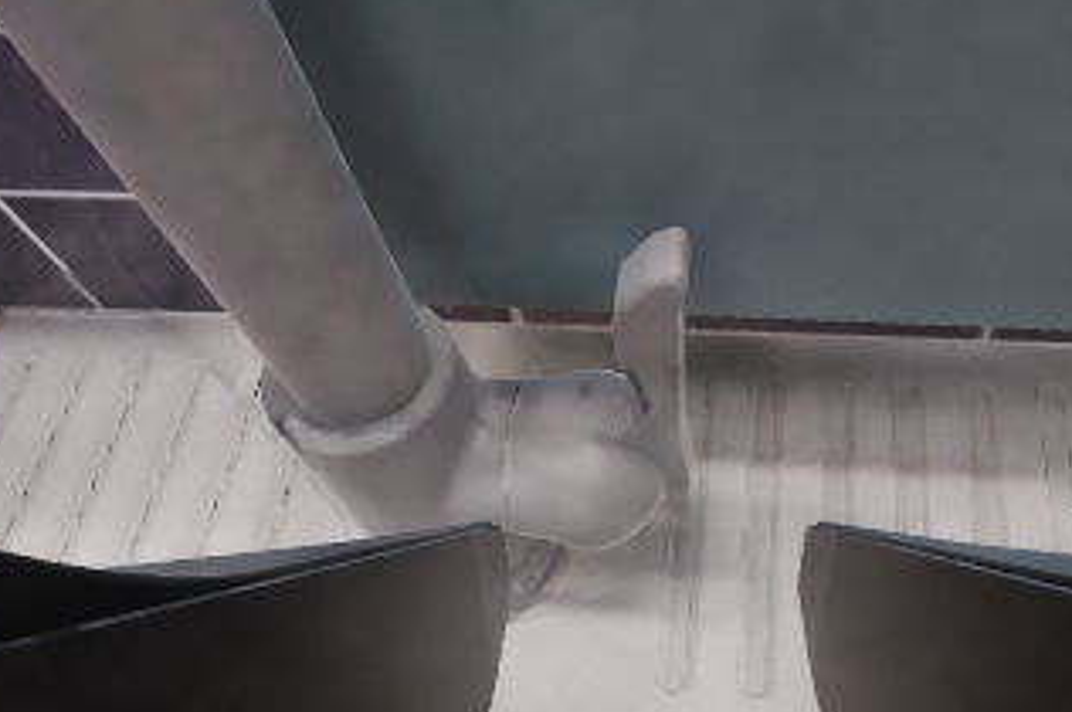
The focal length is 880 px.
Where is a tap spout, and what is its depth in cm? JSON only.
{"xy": [188, 110], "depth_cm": 9.5}
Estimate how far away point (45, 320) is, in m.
0.267
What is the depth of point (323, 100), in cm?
13.8
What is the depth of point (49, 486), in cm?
23.9
